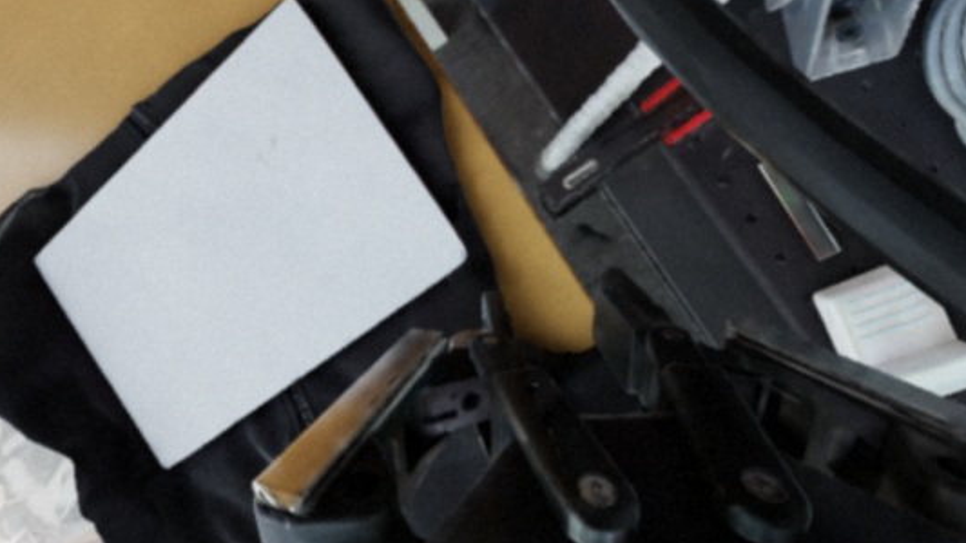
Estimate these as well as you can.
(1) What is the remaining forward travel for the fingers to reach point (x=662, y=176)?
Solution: Roughly 10.6 cm ahead of the tips.
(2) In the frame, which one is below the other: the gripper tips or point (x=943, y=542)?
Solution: In the frame, point (x=943, y=542) is below the gripper tips.
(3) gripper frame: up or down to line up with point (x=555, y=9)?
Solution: You'd move up.
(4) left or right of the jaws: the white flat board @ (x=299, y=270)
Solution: Hmm, left.
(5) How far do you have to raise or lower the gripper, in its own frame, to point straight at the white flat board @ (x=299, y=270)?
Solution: Move the gripper 2.9 cm down.
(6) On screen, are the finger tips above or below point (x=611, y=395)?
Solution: The finger tips appear above point (x=611, y=395) in the photo.
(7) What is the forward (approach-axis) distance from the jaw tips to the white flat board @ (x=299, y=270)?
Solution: That'd be 12.8 cm.
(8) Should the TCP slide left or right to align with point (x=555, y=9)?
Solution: Right, that's it.
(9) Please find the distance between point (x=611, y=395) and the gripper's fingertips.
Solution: The fingertips are 12.3 cm from point (x=611, y=395).
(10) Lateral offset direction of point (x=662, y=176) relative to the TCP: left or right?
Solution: Right, no doubt.
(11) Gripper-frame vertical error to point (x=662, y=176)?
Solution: 3.6 cm up in the wrist view.
